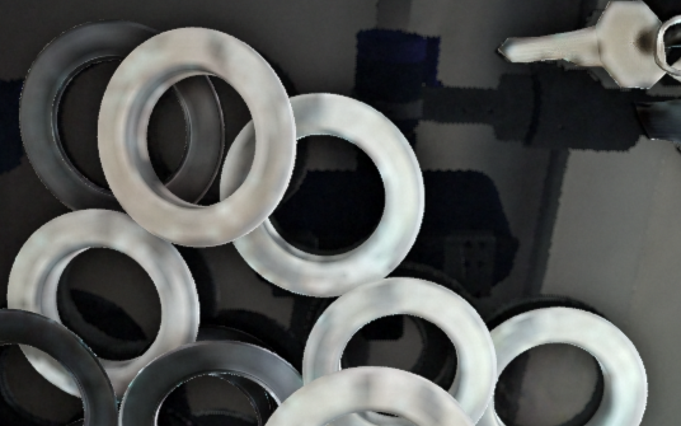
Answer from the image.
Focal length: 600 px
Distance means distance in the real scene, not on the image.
straight-line distance the point at (x=330, y=393) to the point at (x=212, y=163) - 8.8 cm
the point at (x=459, y=190) depth value - 19.9 cm
the point at (x=616, y=171) depth from viewpoint - 19.4 cm
distance from the point at (x=61, y=333) to the point at (x=616, y=171) - 19.1 cm
foreground pick, the point at (x=61, y=333) vs the point at (x=330, y=393) - the point at (x=330, y=393)
depth of the point at (x=244, y=247) - 19.9 cm
camera range to the point at (x=625, y=40) - 17.9 cm
the point at (x=212, y=163) observed depth - 20.3 cm
